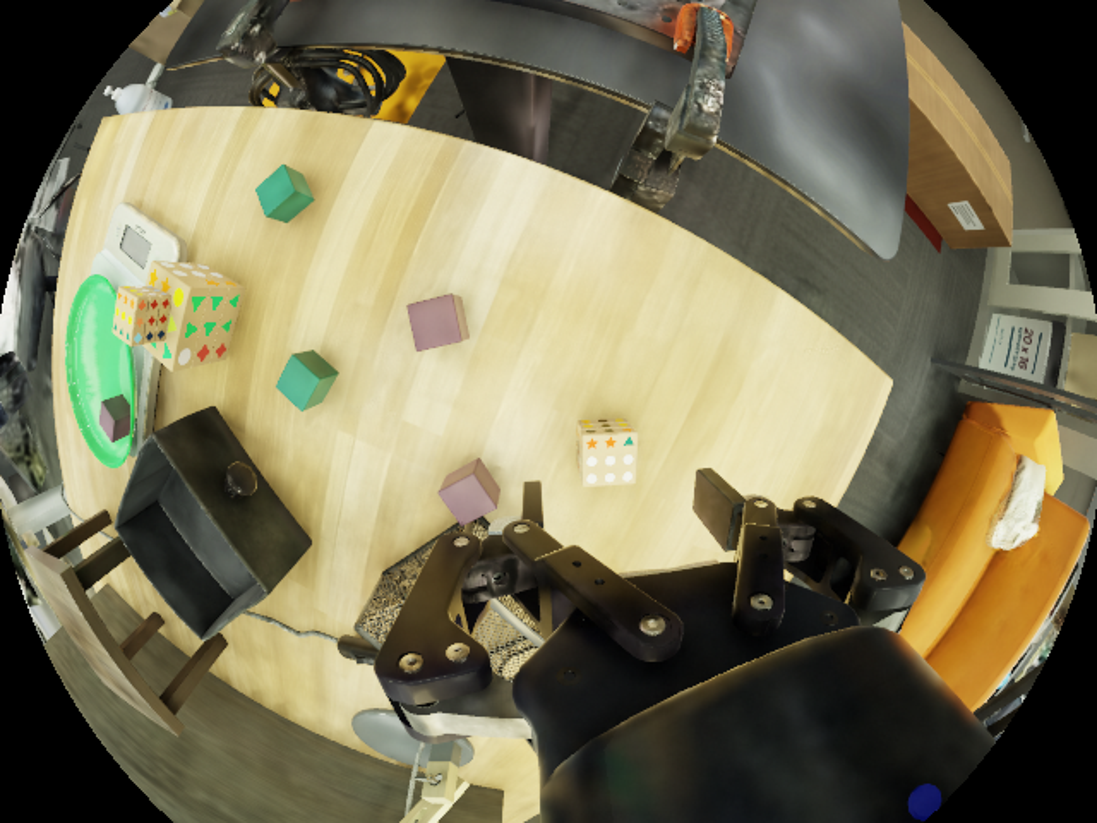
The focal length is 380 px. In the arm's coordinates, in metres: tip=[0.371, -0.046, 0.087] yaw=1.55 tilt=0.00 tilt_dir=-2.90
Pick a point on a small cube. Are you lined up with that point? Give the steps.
Small cube: pixel (609, 465)
Going straight down, the gripper lands at: (606, 461)
Gap right in the image ≈ 0.001 m
Gap up in the image ≈ -0.002 m
Image right, in the arm's axes = (cos(yaw), sin(yaw)) = (cos(1.55), sin(1.55)) = (0.021, 1.000)
Image up, in the arm's axes = (-sin(yaw), cos(yaw)) = (-1.000, 0.021)
Move = gap right × image right + gap up × image up = 0.001 × (0.021, 1.000) + (-0.002) × (-1.000, 0.021) = (0.002, 0.001) m
New position = tip + move = (0.371, -0.046) + (0.002, 0.001) = (0.373, -0.045) m
Distance to move = √(0.002² + 0.001²) = 0.002 m
Lined up (within 0.02 m)? 0.002 < 0.02, so yes
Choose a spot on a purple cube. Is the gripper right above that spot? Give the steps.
Purple cube: pixel (467, 486)
Going straight down, the gripper lands at: (606, 461)
Gap right in the image ≈ -0.077 m
Gap up in the image ≈ -0.012 m
Image right, in the arm's axes = (cos(yaw), sin(yaw)) = (cos(1.55), sin(1.55)) = (0.021, 1.000)
Image up, in the arm's axes = (-sin(yaw), cos(yaw)) = (-1.000, 0.021)
Move = gap right × image right + gap up × image up = -0.077 × (0.021, 1.000) + (-0.012) × (-1.000, 0.021) = (0.010, -0.077) m
New position = tip + move = (0.371, -0.046) + (0.010, -0.077) = (0.381, -0.123) m
Distance to move = √(0.010² + (-0.077)²) = 0.078 m
Lined up (within 0.02 m)? 0.078 ≥ 0.02, so no
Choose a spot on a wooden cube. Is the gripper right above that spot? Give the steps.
Wooden cube: pixel (197, 324)
Going straight down, the gripper lands at: (606, 461)
Gap right in the image ≈ -0.245 m
Gap up in the image ≈ 0.099 m
Image right, in the arm's axes = (cos(yaw), sin(yaw)) = (cos(1.55), sin(1.55)) = (0.021, 1.000)
Image up, in the arm's axes = (-sin(yaw), cos(yaw)) = (-1.000, 0.021)
Move = gap right × image right + gap up × image up = -0.245 × (0.021, 1.000) + 0.099 × (-1.000, 0.021) = (-0.104, -0.243) m
New position = tip + move = (0.371, -0.046) + (-0.104, -0.243) = (0.267, -0.289) m
Distance to move = √((-0.104)² + (-0.243)²) = 0.264 m
Lined up (within 0.02 m)? 0.264 ≥ 0.02, so no
